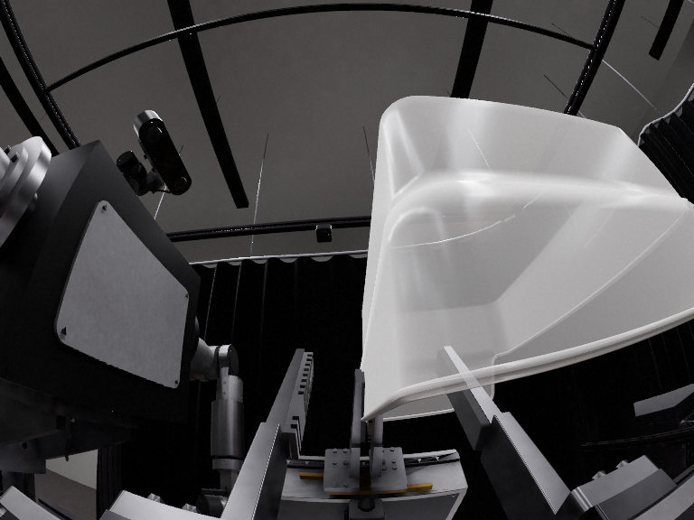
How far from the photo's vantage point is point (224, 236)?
1517mm

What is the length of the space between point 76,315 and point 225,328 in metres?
1.665

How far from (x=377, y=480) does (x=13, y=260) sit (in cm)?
33.9

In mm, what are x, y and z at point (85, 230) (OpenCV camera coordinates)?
(-231, -26, 209)

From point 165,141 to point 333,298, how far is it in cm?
153.5

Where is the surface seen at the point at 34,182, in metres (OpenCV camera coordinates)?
(-0.245, -0.061, 0.153)

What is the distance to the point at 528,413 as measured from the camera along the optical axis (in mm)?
1297

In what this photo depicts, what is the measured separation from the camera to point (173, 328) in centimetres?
35.5

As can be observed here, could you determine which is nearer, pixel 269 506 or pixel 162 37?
pixel 269 506

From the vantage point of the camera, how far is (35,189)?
155 mm

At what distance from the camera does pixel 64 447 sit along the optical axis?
23.7 cm

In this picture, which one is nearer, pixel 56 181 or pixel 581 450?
pixel 56 181

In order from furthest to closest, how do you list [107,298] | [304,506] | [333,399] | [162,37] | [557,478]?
1. [333,399]
2. [162,37]
3. [107,298]
4. [304,506]
5. [557,478]

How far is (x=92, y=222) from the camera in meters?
0.217

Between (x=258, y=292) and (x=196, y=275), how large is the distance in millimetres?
1472

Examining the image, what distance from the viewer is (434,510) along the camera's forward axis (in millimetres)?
194

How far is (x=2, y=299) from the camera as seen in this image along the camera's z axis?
0.134 meters

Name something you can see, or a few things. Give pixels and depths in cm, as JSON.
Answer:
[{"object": "clear plastic bin", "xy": [511, 193], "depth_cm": 6.3}]
